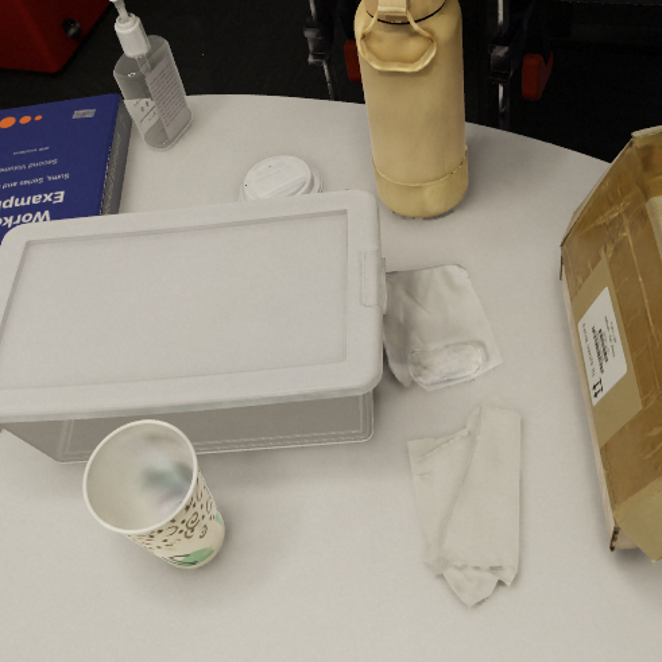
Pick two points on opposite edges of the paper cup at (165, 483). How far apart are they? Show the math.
True span ≈ 8.1 cm
Endpoints: (133, 541), (190, 440)
Span in the image = sqrt((190 - 133)^2 + (541 - 440)^2) = 116 px
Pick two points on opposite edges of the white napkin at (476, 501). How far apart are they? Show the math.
True span ≈ 8.1 cm
Endpoints: (416, 501), (518, 501)
Span in the image = 518 - 416 = 102 px
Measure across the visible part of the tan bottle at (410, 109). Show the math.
True span ≈ 8.9 cm
Endpoints: (366, 112), (464, 107)
Span in the image = sqrt((464 - 366)^2 + (112 - 107)^2) = 98 px
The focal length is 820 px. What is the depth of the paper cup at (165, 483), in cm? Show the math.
Distance from the camera = focal length * true span / span in the image = 820 * 8.1 / 116 = 57.3 cm
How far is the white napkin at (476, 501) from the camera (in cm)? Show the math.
Distance from the camera = focal length * true span / span in the image = 820 * 8.1 / 102 = 65.1 cm
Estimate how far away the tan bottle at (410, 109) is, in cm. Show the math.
Distance from the camera = focal length * true span / span in the image = 820 * 8.9 / 98 = 74.5 cm
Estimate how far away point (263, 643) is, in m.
0.618
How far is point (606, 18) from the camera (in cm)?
209.4
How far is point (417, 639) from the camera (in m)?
0.603
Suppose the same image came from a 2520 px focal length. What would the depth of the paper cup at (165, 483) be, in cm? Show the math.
Distance from the camera = focal length * true span / span in the image = 2520 * 8.1 / 116 = 176.0 cm
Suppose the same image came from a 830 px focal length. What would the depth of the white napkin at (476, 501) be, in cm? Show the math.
Distance from the camera = focal length * true span / span in the image = 830 * 8.1 / 102 = 65.9 cm
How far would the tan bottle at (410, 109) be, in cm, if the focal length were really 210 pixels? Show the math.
Distance from the camera = focal length * true span / span in the image = 210 * 8.9 / 98 = 19.1 cm
